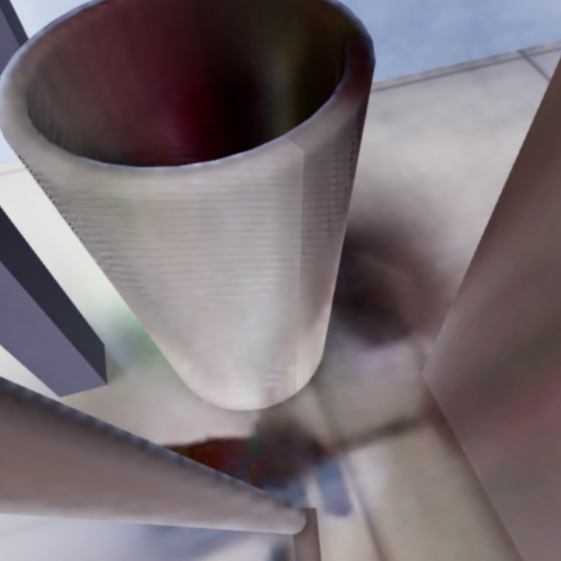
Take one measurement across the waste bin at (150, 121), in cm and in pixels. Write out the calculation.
Physical span ≈ 15.2 cm
Edges: (96, 263), (375, 58)
Apparent span = √((375 − 96)² + (263 − 58)²) = 346 px
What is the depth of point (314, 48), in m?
0.247
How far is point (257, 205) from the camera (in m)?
0.183
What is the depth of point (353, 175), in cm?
23.2
